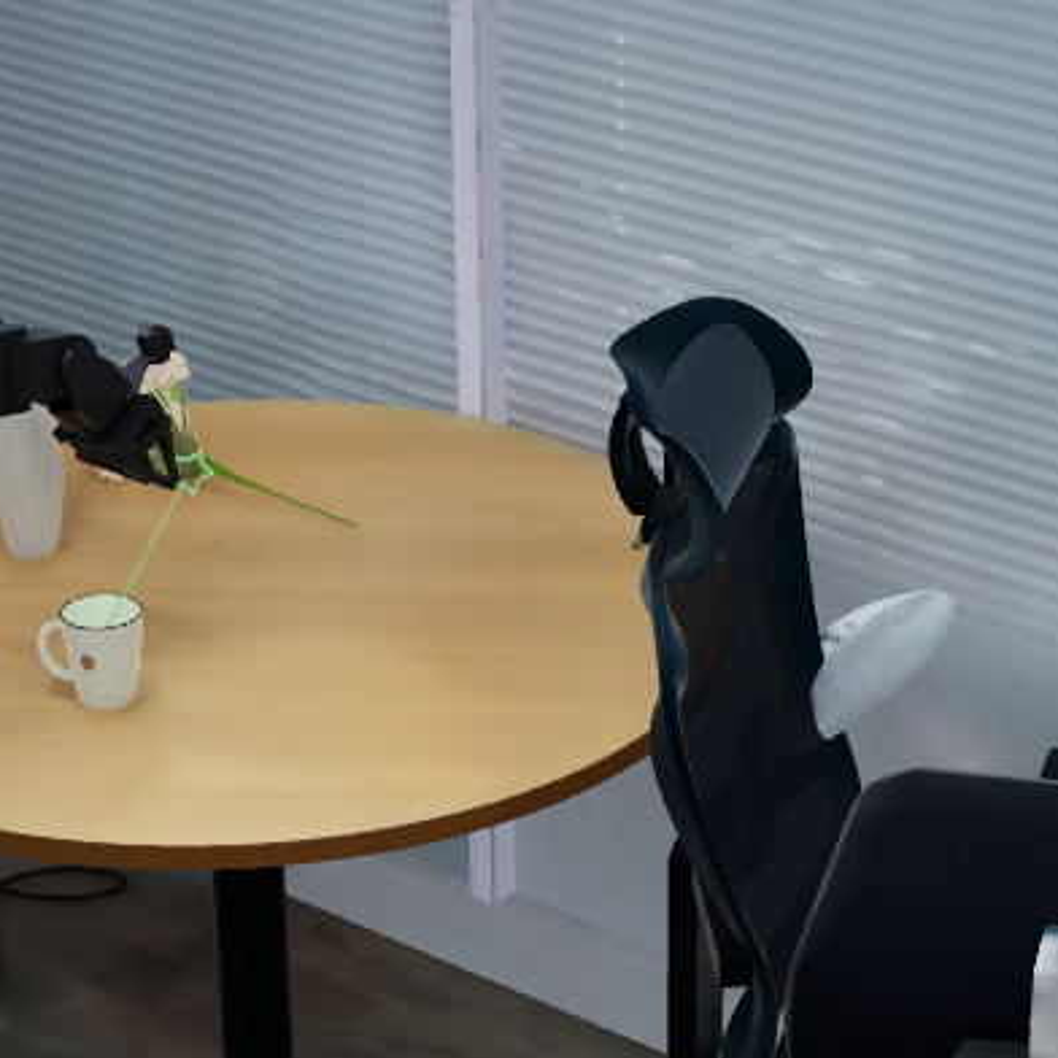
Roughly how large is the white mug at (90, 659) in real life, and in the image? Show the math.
Physical span ≈ 10.8 cm
Edge pixels: (90, 593), (90, 706)
Apparent span = 706 − 593 = 113 px
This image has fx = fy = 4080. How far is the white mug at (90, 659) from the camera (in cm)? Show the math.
Depth = focal length × physical span ÷ apparent span = 4080 × 10.8 ÷ 113 = 389.9 cm
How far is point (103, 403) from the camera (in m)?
3.765
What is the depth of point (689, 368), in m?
3.598
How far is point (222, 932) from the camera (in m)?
4.225
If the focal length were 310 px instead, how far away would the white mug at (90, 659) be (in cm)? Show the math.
Depth = focal length × physical span ÷ apparent span = 310 × 10.8 ÷ 113 = 29.6 cm
